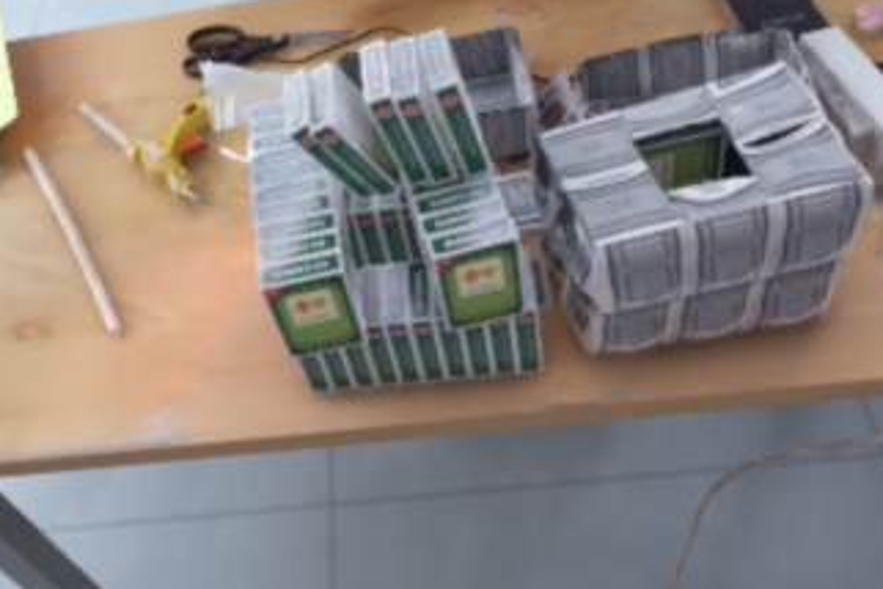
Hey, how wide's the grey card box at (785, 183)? 199 millimetres
